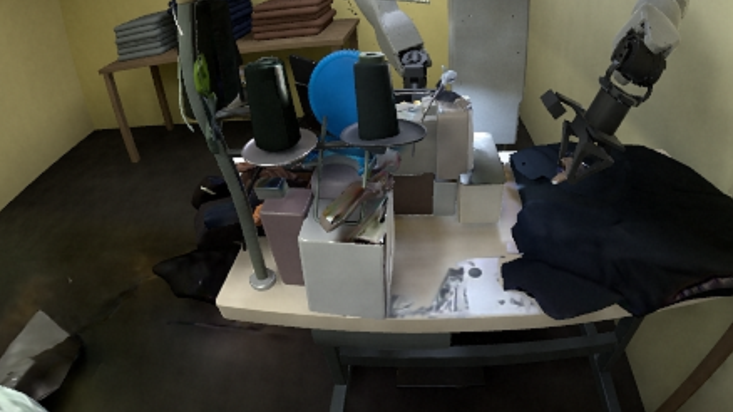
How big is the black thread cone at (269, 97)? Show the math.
Real span ≈ 11.2 cm
Edge pixels: (261, 58), (280, 150)
Span in the image = √((280 − 261)² + (150 − 58)²) = 94 px
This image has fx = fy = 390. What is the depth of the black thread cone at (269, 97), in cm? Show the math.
Depth = focal length × real span ÷ span in the image = 390 × 11.2 ÷ 94 = 46.5 cm
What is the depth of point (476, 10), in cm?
84.4
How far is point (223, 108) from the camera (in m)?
0.512
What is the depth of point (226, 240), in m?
0.629
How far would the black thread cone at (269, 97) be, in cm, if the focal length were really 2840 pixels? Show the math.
Depth = focal length × real span ÷ span in the image = 2840 × 11.2 ÷ 94 = 338.4 cm
